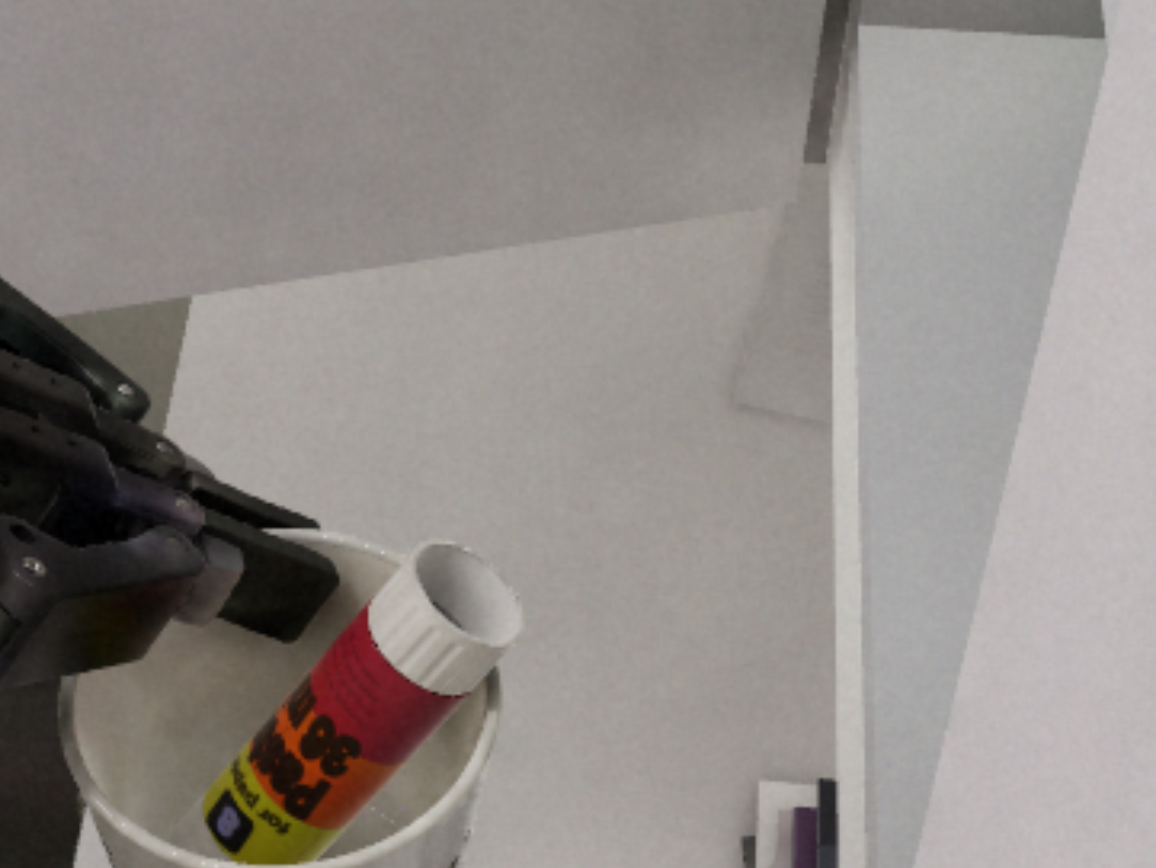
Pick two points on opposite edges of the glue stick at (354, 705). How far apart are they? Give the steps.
Actual size ≈ 2.9 cm
Edges: (310, 666), (410, 755)
Size in the image = √((410 − 310)² + (755 − 666)²) = 134 px
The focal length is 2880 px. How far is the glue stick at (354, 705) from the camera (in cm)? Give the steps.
Depth = focal length × actual size / size in the image = 2880 × 2.9 / 134 = 62.3 cm
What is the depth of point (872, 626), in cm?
70.5
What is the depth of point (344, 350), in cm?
157.1
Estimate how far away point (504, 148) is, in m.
0.871
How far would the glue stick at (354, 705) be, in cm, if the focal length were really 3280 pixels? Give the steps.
Depth = focal length × actual size / size in the image = 3280 × 2.9 / 134 = 71.0 cm
